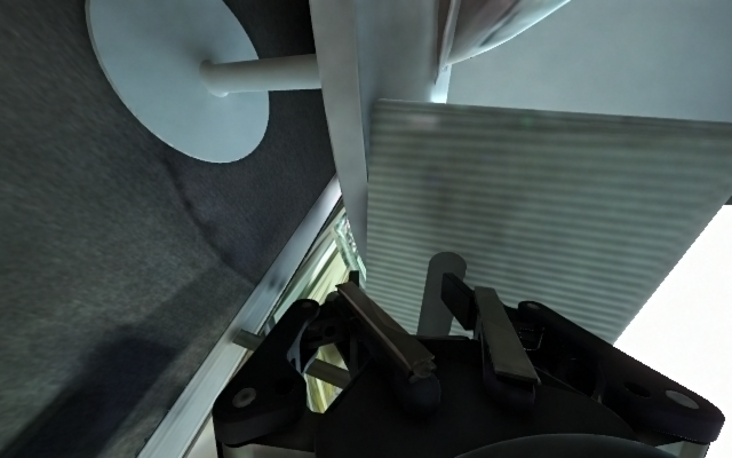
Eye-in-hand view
what move, relative to the hand itself, reaches the spot at (399,74)
I need it in cm.
Answer:
Shift 0.3 cm to the right, 15.9 cm up and 4.4 cm forward.
Give the two-axis move, ignoring depth, that centers the gripper on the spot at (347,190). I need it in cm.
Answer:
Jog 3.9 cm to the left and 6.7 cm up.
Needed: the hand-frame displacement taking the fingertips to the spot at (379,289). I need it in cm.
Answer:
Move the gripper 1.4 cm to the left, 1.2 cm down and 1.0 cm forward.
